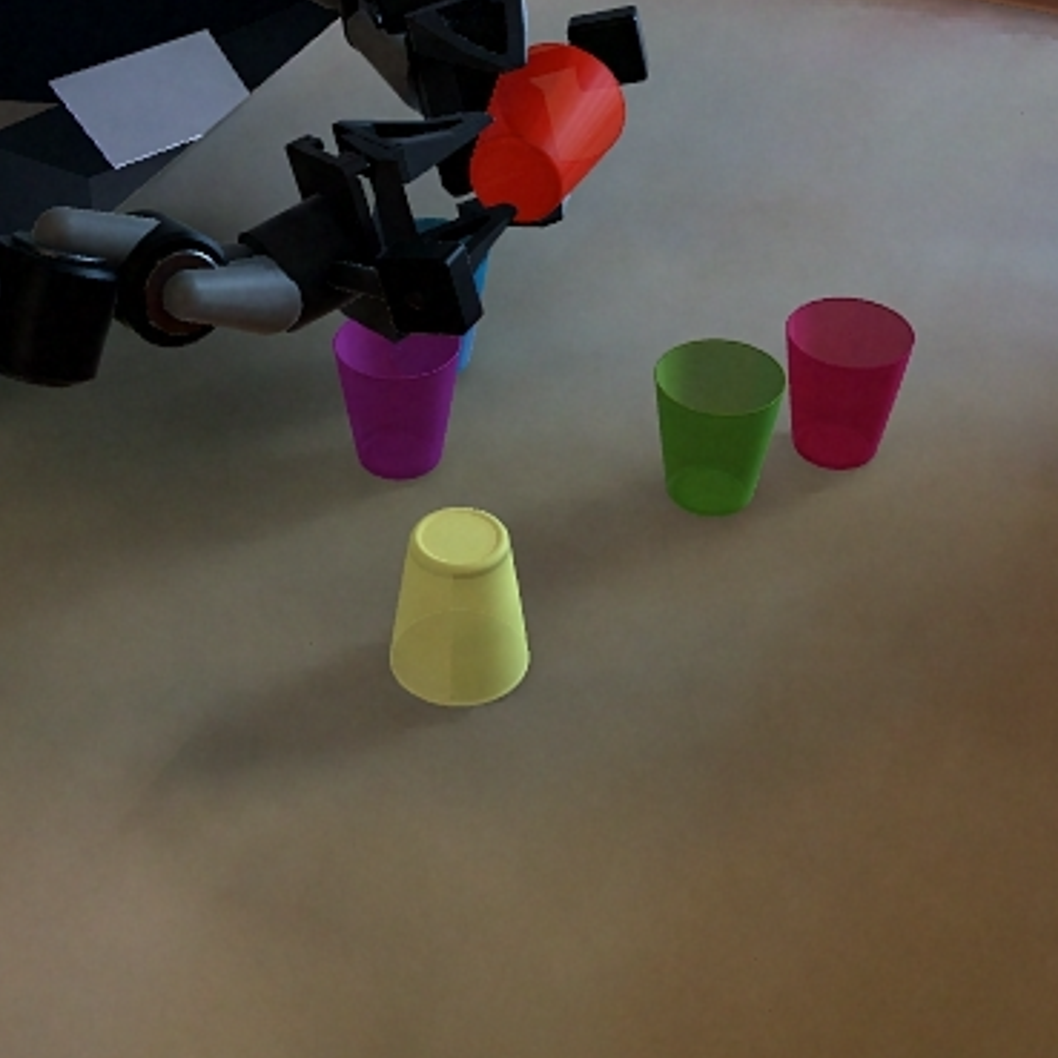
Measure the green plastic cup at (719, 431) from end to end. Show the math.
Actual size ~ 10.6 cm
Edge pixels: (719, 338), (719, 515)
Apparent size = 515 - 338 = 177 px
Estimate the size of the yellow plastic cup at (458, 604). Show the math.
Actual size ~ 10.5 cm
Edge pixels: (458, 508), (458, 704)
Apparent size = 704 - 508 = 196 px
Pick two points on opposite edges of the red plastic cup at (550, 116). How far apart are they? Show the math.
Actual size ~ 10.4 cm
Edge pixels: (477, 197), (599, 63)
Apparent size = sqrt((599 - 477)**2 + (197 - 63)**2) = 181 px
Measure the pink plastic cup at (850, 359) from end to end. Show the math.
Actual size ~ 10.6 cm
Edge pixels: (850, 298), (850, 469)
Apparent size = 469 - 298 = 171 px
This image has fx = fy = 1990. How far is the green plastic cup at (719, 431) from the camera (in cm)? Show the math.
Depth = focal length * actual size / apparent size = 1990 * 10.6 / 177 = 119.2 cm
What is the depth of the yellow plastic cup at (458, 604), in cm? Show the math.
Depth = focal length * actual size / apparent size = 1990 * 10.5 / 196 = 106.6 cm
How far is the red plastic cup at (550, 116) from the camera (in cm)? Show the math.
Depth = focal length * actual size / apparent size = 1990 * 10.4 / 181 = 114.3 cm
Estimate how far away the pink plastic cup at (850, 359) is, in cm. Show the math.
Depth = focal length * actual size / apparent size = 1990 * 10.6 / 171 = 123.4 cm
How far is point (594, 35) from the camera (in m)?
1.168
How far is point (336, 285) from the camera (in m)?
0.985
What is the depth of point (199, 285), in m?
0.938
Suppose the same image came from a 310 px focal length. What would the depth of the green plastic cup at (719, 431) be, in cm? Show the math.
Depth = focal length * actual size / apparent size = 310 * 10.6 / 177 = 18.6 cm
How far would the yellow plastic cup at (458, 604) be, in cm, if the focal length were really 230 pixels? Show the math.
Depth = focal length * actual size / apparent size = 230 * 10.5 / 196 = 12.3 cm
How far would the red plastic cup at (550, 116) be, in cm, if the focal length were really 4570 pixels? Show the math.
Depth = focal length * actual size / apparent size = 4570 * 10.4 / 181 = 262.6 cm
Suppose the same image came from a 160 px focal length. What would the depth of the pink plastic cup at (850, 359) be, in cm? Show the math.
Depth = focal length * actual size / apparent size = 160 * 10.6 / 171 = 9.9 cm
